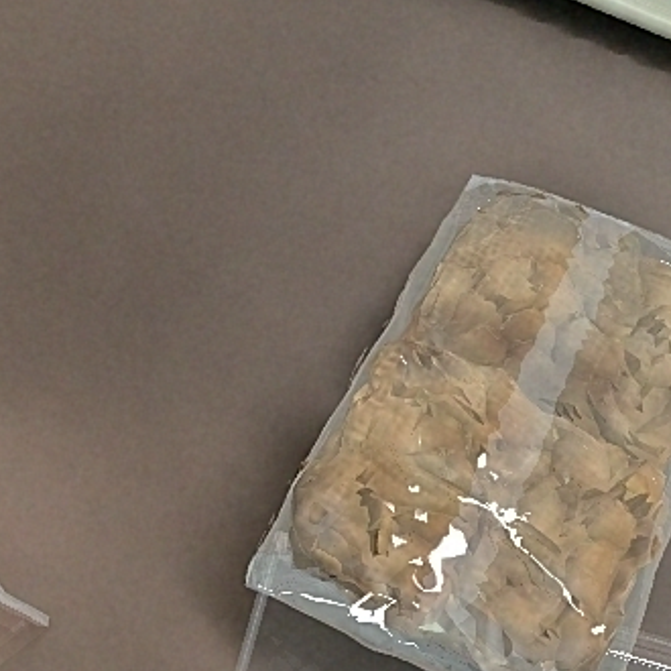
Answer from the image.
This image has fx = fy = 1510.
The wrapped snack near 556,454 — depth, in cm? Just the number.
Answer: 27.6
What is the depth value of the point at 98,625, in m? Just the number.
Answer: 0.318
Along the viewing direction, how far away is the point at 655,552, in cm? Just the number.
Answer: 27.8
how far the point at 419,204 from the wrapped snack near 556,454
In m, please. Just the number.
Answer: 0.089
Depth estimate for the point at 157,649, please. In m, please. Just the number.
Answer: 0.318
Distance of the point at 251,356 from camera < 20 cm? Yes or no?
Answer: No.
